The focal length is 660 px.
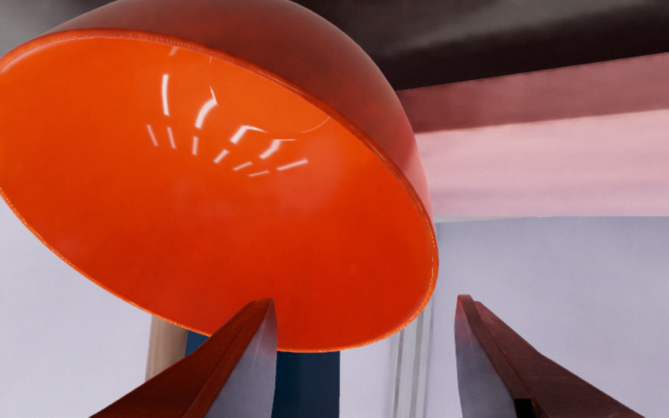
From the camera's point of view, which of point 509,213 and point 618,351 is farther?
point 618,351

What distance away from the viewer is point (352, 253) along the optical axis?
0.645 ft

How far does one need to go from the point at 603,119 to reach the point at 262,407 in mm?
100

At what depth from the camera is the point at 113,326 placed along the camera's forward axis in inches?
24.07

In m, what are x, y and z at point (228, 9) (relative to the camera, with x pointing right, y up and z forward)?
(-0.021, 0.039, 0.129)

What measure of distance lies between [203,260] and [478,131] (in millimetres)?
95

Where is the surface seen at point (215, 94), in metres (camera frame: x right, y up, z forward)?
(-0.036, 0.035, 0.200)

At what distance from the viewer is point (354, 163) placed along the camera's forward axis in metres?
0.197

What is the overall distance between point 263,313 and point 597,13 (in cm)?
10.7

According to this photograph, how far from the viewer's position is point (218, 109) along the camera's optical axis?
8.01 inches

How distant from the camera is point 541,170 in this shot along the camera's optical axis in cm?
22.0

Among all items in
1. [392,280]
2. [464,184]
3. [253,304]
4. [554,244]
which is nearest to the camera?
[253,304]

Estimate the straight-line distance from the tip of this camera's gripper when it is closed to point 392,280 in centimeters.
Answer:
3.8

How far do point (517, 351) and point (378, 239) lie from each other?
0.281 ft

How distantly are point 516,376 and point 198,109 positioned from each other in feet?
0.452

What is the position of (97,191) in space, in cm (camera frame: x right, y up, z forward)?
(-7.0, 0.5, 19.4)

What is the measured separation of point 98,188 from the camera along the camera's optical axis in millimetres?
194

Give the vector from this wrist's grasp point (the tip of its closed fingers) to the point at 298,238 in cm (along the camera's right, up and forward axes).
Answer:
(-1.7, 0.8, 6.9)

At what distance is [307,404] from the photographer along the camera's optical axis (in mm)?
308

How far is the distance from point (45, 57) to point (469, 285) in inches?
24.40

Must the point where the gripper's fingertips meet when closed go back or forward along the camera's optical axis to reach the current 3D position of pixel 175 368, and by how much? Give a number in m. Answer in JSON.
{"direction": "back", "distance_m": 0.040}

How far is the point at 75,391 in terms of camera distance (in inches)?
23.27

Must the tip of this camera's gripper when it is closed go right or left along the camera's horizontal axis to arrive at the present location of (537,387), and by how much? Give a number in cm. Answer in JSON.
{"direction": "right", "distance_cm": 2.2}

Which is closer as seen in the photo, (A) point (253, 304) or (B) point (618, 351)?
(A) point (253, 304)

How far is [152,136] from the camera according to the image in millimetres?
201

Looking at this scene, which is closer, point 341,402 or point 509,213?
point 509,213

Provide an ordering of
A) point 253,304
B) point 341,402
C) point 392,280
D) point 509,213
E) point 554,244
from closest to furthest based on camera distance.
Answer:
1. point 253,304
2. point 392,280
3. point 509,213
4. point 554,244
5. point 341,402
